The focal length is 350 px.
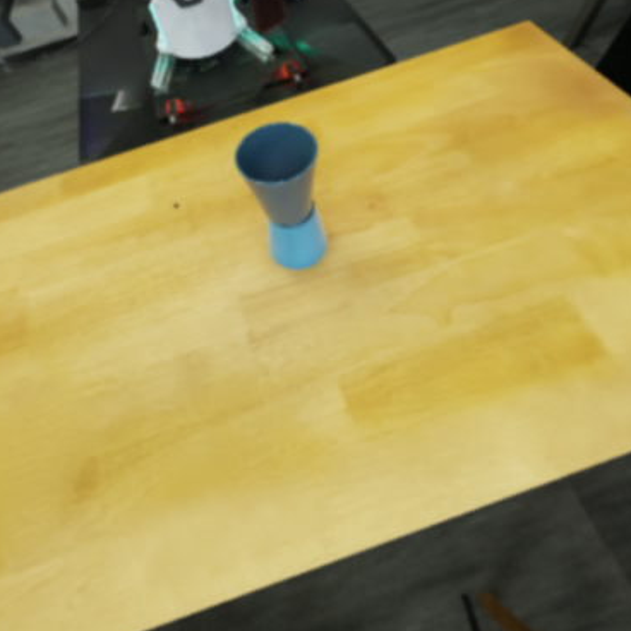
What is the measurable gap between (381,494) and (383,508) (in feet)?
0.034

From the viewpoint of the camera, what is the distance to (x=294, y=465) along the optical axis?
0.381 m

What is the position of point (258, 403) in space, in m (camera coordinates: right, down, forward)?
(-0.066, 0.087, 0.400)

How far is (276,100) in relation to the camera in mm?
595

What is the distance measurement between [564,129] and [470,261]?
265mm

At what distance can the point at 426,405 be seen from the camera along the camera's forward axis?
1.289 feet

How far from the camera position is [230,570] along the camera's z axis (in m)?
0.359

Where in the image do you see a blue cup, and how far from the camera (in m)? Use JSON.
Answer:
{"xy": [306, 244], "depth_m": 0.404}

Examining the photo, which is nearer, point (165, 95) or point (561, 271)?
point (561, 271)

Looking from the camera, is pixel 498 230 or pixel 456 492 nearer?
pixel 456 492

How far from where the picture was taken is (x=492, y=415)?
388mm

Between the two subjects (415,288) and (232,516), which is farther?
(415,288)

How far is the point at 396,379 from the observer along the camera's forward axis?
1.317ft

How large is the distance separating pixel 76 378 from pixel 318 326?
0.967 feet

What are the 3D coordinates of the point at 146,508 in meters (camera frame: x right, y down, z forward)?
(-0.171, 0.182, 0.375)

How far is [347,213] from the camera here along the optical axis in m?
0.469

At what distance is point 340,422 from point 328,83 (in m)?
0.585

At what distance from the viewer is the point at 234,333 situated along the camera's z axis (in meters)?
0.425
